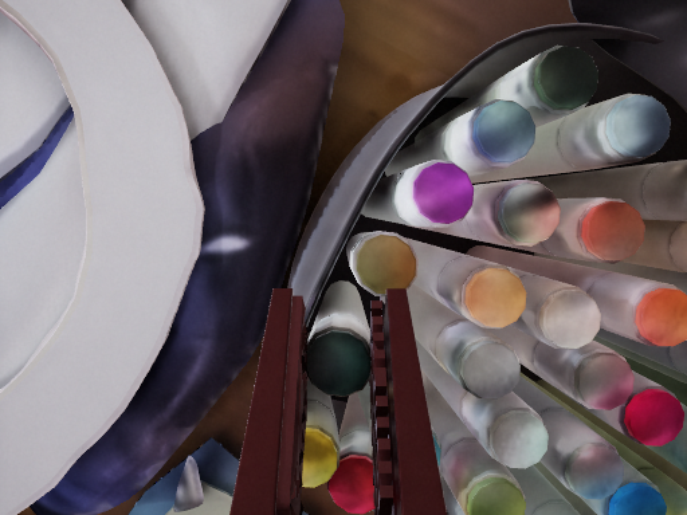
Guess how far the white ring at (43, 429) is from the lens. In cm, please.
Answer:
roughly 22.2 cm
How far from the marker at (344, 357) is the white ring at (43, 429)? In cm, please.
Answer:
roughly 14.7 cm
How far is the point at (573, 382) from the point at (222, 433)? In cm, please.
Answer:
roughly 18.4 cm
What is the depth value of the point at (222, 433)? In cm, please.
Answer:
roughly 28.6 cm
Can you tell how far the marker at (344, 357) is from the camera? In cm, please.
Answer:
roughly 12.7 cm
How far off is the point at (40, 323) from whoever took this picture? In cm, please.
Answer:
roughly 22.4 cm
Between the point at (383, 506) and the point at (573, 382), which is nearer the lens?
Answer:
the point at (383, 506)
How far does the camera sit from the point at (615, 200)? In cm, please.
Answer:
roughly 14.1 cm
